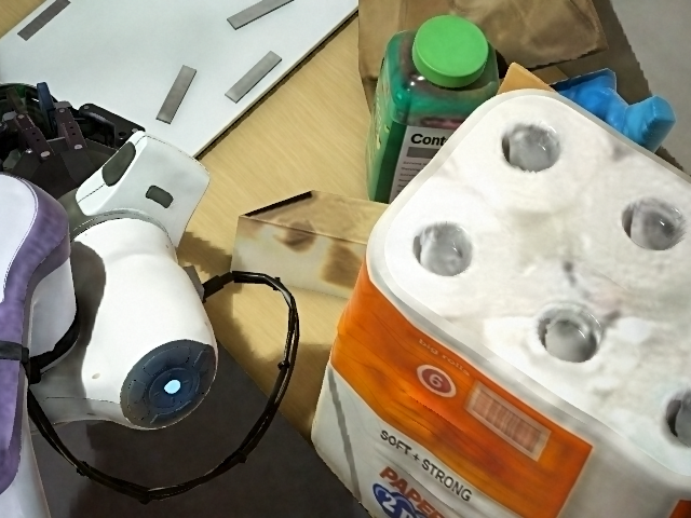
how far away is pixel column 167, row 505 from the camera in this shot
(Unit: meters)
1.84 m
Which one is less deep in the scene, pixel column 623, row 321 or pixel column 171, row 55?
Pixel column 623, row 321
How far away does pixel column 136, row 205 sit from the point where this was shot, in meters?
1.62 m
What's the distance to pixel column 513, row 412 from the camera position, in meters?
1.64 m
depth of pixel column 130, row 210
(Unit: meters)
1.62 m
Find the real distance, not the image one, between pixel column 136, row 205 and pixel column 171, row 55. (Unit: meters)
0.47 m
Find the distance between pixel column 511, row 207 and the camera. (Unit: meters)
1.70 m
